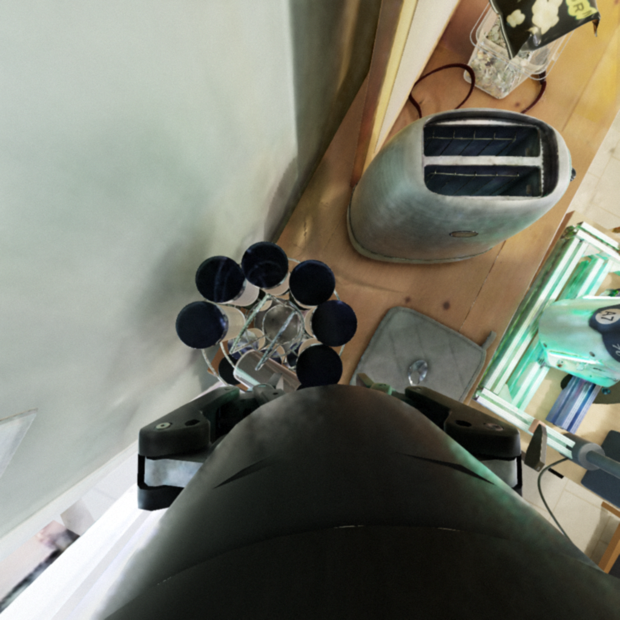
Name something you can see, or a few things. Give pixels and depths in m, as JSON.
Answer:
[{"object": "silver toaster", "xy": [473, 190], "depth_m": 0.336}]

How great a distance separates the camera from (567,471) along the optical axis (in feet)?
1.874

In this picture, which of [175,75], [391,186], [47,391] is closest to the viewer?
[175,75]

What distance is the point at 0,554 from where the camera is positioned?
21.2cm

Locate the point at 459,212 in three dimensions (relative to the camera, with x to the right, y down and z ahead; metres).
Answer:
(0.183, -0.119, 0.278)

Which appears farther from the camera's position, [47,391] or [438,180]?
[438,180]

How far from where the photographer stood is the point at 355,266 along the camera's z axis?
1.495 ft

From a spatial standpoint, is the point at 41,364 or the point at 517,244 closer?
the point at 41,364

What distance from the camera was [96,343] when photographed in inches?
7.81

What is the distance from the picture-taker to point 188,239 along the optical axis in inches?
9.50

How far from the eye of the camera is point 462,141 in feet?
1.020

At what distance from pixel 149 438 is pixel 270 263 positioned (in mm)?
162

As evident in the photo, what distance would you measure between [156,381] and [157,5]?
1.230 ft

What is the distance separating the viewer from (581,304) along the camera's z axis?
47.7 cm

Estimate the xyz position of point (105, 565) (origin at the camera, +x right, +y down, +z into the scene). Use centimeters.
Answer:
(-69.4, 86.9, 76.9)

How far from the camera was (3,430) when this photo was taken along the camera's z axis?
15.5 cm

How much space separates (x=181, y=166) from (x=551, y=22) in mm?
636

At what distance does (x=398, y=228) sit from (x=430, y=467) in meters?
0.346
